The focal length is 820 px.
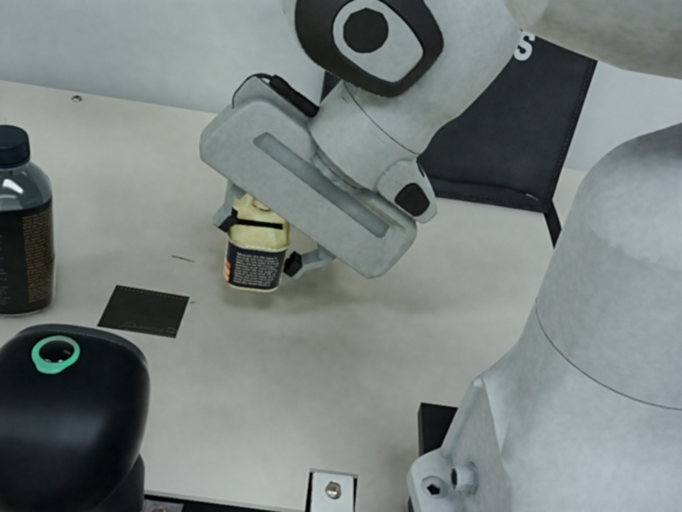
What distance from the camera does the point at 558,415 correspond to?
400 millimetres

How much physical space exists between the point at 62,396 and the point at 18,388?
0.085ft

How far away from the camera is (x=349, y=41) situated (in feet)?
1.844

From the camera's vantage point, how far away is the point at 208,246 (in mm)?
844

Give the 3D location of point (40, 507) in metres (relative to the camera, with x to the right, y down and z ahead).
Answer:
(-0.173, 0.145, 0.470)

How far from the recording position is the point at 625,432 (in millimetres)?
387

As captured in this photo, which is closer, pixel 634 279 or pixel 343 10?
pixel 634 279

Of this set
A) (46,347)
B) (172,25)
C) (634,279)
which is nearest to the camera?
(634,279)

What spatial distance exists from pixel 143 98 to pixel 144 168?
0.166 m

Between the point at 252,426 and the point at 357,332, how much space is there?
156 mm

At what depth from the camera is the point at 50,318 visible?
724 millimetres

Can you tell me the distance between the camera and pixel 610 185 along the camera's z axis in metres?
0.366

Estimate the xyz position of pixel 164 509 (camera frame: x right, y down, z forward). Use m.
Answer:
(-0.126, 0.181, 0.583)

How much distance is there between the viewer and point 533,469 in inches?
15.86

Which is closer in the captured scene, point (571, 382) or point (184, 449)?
point (571, 382)

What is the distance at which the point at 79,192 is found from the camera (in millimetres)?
886

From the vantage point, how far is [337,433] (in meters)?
0.667

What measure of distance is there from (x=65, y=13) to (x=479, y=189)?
55.3 cm

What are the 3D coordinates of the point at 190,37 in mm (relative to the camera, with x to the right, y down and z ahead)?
(-187, -272, 1018)

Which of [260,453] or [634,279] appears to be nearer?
[634,279]

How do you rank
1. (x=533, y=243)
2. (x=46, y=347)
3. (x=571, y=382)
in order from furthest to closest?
(x=533, y=243), (x=46, y=347), (x=571, y=382)

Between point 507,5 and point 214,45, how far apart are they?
75.9 centimetres

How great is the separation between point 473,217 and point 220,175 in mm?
303
